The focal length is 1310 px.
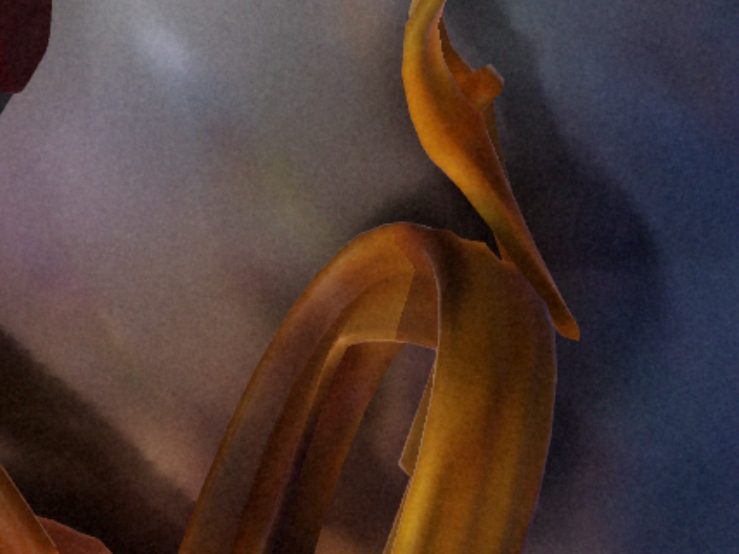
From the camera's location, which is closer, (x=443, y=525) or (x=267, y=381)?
(x=443, y=525)

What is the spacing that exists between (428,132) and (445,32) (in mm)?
20

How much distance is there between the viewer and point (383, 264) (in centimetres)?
19.6

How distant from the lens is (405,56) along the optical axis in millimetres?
169

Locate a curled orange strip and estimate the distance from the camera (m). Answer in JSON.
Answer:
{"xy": [469, 499], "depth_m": 0.160}

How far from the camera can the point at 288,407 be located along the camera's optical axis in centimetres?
20.5

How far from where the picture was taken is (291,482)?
0.650 ft

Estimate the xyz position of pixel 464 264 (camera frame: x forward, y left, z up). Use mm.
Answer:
(175, -13, 2)

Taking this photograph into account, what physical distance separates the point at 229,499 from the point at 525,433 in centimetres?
5.7

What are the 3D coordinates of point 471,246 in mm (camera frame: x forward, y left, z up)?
(181, -14, 4)

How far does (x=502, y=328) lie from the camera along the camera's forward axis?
17.1 cm

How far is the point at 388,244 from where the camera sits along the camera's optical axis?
191 millimetres

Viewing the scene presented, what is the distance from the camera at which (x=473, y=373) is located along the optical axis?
0.540ft

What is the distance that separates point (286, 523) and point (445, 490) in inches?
2.26

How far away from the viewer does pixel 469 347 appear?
0.17m

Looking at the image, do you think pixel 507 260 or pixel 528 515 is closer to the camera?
pixel 528 515

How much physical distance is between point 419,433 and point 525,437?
1.5 centimetres
